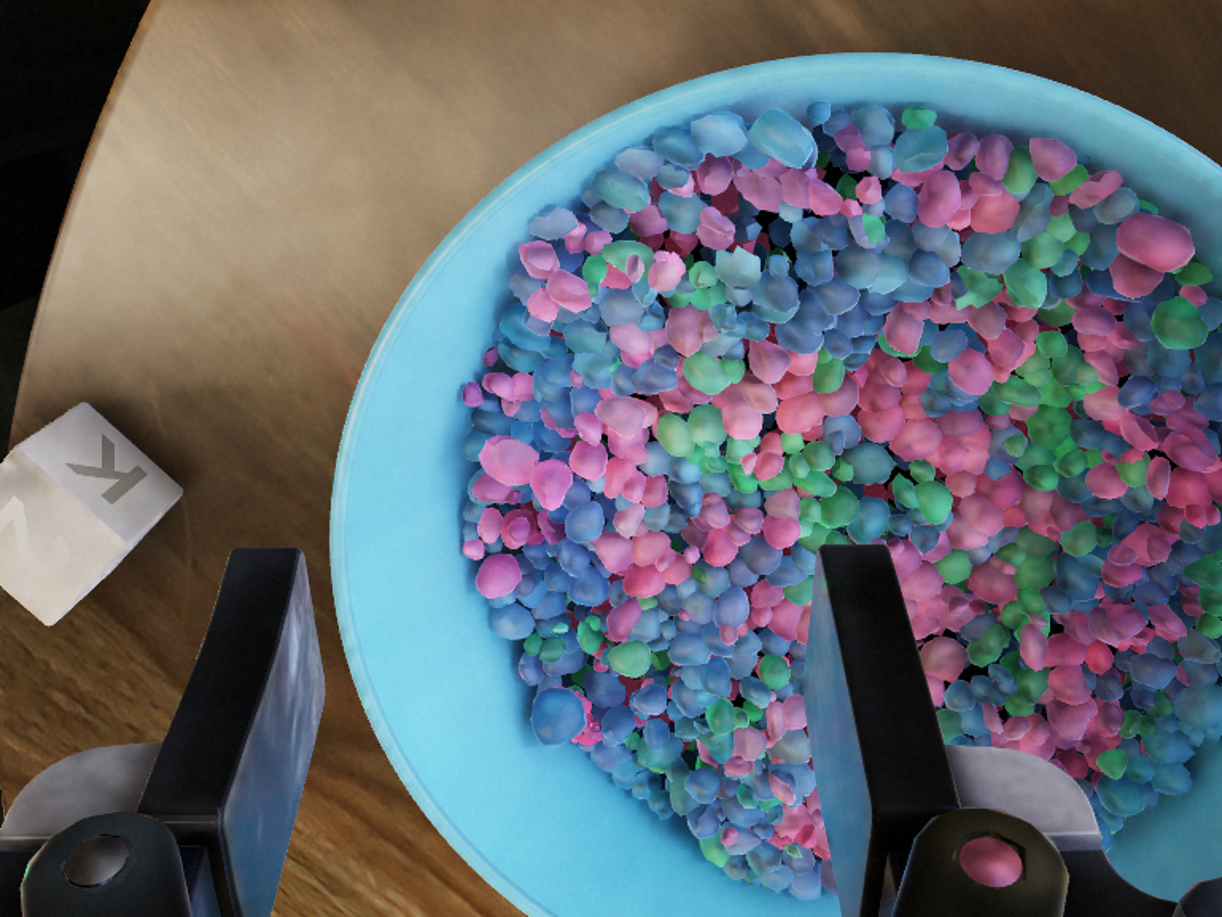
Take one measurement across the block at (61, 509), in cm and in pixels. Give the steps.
Physical span ≈ 3.1 cm
Endpoints: (5, 457), (119, 563)
Span in the image = √((119 - 5)² + (563 - 457)²) = 156 px
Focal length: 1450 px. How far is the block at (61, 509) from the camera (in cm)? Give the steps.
Depth = focal length × physical span / span in the image = 1450 × 3.1 / 156 = 28.8 cm
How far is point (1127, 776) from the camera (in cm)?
26.5
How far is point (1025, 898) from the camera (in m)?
0.11
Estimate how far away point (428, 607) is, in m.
0.27
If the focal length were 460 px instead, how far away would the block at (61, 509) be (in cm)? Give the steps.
Depth = focal length × physical span / span in the image = 460 × 3.1 / 156 = 9.1 cm
